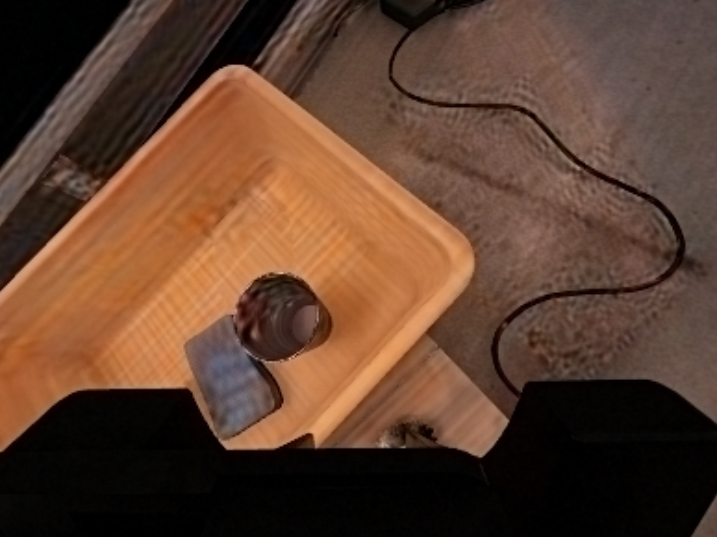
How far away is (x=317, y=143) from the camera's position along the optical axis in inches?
10.75

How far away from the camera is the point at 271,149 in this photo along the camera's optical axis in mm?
382

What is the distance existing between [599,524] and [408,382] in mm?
296

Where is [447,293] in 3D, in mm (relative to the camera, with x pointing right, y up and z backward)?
(59, -17, -220)

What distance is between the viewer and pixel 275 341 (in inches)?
12.30

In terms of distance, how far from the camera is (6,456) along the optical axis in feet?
0.116

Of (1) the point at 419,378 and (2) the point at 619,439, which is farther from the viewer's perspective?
(1) the point at 419,378

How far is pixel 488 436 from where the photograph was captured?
30.6 centimetres

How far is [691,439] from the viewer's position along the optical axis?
39 mm

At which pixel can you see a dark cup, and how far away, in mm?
(297, 315), 358 mm

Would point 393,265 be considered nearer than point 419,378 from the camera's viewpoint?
No

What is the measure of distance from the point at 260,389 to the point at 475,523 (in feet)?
1.074

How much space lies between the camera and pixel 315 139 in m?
0.271

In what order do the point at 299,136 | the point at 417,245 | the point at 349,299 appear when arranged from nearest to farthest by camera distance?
the point at 417,245
the point at 299,136
the point at 349,299

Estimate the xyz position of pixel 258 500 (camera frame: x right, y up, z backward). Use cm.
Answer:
(-1.0, -2.4, -3.3)

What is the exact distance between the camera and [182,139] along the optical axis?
31.3 centimetres

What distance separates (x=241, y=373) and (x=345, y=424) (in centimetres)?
11.9

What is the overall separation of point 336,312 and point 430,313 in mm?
155
